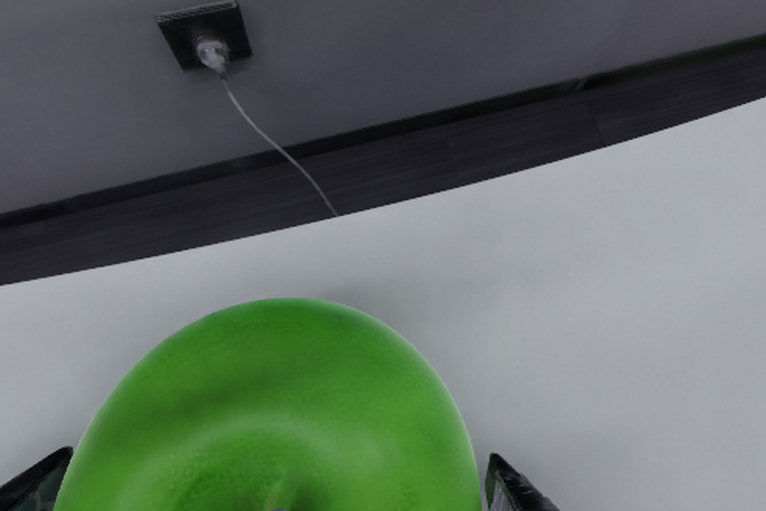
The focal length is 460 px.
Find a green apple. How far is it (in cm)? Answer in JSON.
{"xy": [236, 507], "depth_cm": 7.0}
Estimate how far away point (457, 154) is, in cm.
88.1
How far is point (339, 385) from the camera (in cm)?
7.1
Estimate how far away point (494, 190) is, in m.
0.154
